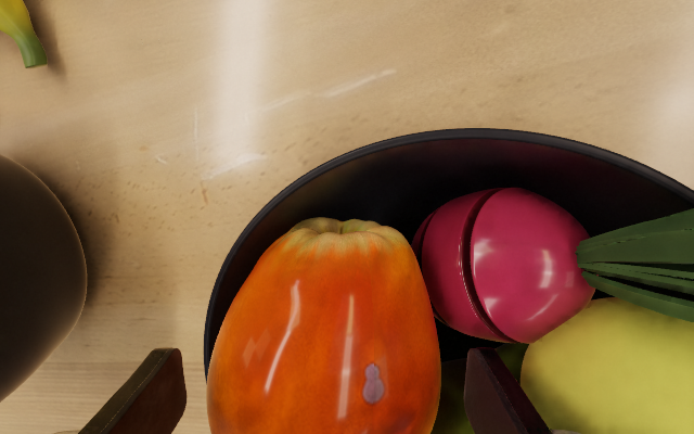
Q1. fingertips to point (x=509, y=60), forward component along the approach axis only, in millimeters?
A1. Around 45 mm.

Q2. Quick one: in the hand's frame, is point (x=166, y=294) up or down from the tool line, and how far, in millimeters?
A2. Down by 26 mm.

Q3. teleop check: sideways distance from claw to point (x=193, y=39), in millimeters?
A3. Left by 69 mm.

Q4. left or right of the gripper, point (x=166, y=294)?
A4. Left.

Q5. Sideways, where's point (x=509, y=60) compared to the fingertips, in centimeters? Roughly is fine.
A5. Right by 7 cm.

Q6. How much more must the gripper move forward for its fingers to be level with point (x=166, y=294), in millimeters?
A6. Around 89 mm.

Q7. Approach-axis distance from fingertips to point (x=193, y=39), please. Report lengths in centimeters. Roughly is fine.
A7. Around 8 cm.

